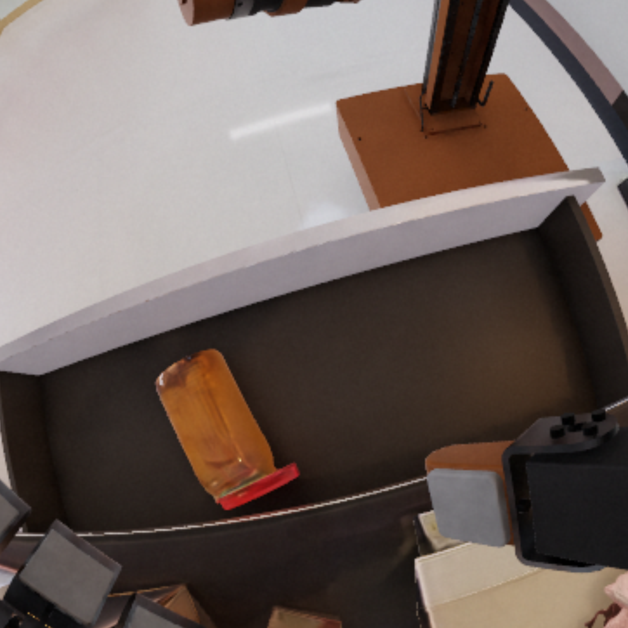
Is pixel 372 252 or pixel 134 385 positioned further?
pixel 134 385

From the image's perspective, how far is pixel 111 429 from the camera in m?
0.387

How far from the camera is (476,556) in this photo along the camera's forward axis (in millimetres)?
160

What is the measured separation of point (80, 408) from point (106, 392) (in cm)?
4.8

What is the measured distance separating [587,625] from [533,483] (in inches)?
7.40

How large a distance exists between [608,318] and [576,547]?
1.020 ft

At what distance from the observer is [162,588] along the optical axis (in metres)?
0.230

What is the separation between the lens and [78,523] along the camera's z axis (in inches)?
14.46

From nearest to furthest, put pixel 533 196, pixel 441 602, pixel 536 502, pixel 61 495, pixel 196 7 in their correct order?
pixel 536 502 → pixel 441 602 → pixel 196 7 → pixel 533 196 → pixel 61 495

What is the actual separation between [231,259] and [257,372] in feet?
0.415

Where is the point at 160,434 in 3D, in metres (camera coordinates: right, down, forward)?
(-0.167, 0.128, 0.378)

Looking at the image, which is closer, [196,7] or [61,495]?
[196,7]

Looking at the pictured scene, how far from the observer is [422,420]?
0.348m

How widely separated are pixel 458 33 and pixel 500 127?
34.1 cm

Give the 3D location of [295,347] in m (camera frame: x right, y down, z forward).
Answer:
(-0.018, 0.034, 0.379)

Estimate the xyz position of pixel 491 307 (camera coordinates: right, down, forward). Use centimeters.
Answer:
(18.1, -0.8, 36.2)

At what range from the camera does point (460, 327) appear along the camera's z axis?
0.362 meters

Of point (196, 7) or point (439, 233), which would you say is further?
point (439, 233)

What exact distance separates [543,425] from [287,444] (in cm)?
30.7

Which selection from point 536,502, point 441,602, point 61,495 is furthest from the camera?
point 61,495

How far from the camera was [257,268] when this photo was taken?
31.1cm

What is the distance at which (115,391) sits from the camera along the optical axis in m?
0.396

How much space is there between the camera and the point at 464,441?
1.107ft
